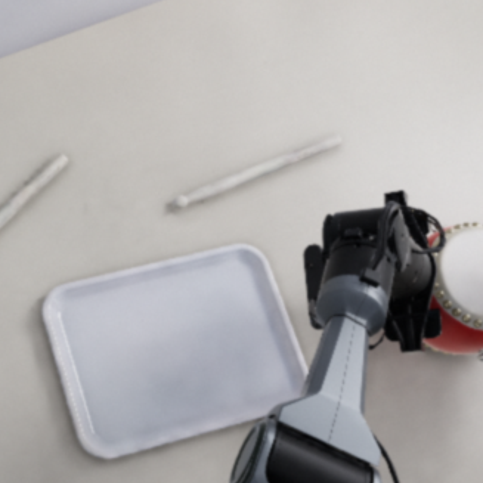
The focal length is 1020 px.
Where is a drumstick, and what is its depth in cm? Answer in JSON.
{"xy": [3, 217], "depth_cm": 112.8}
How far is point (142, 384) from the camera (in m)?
1.091
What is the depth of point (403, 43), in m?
1.310
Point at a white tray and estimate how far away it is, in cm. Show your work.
Location: (170, 368)
Edge pixels: (60, 379), (287, 316)
Size in the image = √((287 − 60)² + (379 − 316)²) = 236 px
Physical size ≈ 26.2 cm
Depth = focal length × physical size / size in the image = 1020 × 26.2 / 236 = 113.2 cm
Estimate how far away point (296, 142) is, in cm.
123.2
